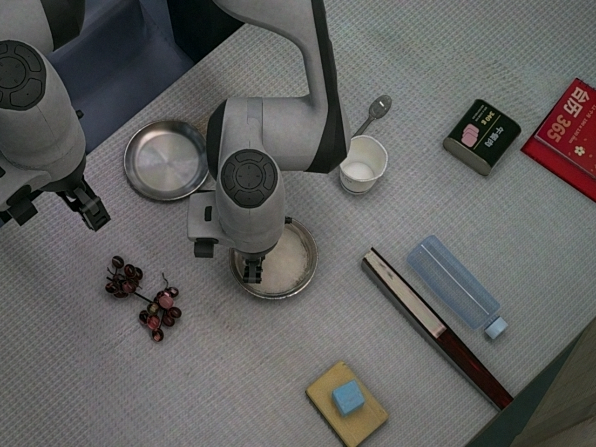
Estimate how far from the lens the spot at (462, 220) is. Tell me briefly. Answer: 1.60 m or so.
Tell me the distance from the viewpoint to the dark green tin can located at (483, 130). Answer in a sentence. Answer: It's 1.59 m away.
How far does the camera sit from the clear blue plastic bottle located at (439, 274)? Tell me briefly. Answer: Depth: 1.51 m.
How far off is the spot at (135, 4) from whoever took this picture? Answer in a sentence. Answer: It's 1.72 m away.
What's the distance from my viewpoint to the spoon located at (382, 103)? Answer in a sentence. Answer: It's 1.66 m away.
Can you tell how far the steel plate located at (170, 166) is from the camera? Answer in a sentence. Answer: It's 1.62 m away.
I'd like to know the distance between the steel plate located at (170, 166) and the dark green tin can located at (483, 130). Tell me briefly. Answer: Somewhere around 0.50 m.
